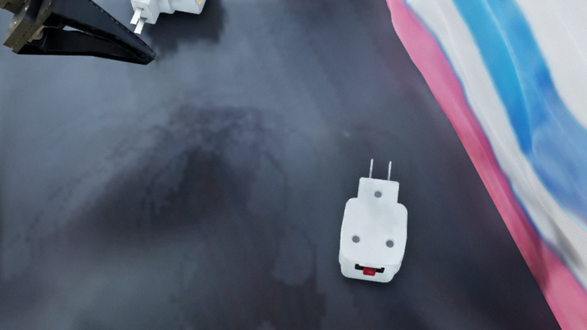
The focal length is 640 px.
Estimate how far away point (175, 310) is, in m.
0.448
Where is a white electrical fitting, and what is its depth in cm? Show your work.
Location: (370, 247)
Endpoints: (367, 280), (381, 180)
Size in pixels = √((381 - 367)² + (280 - 180)²) = 101 px
Real size ≈ 7.1 cm
Distance = focal length · real size / size in pixels = 640 · 7.1 / 101 = 45.0 cm
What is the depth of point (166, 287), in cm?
45.5
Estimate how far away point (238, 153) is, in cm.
49.8
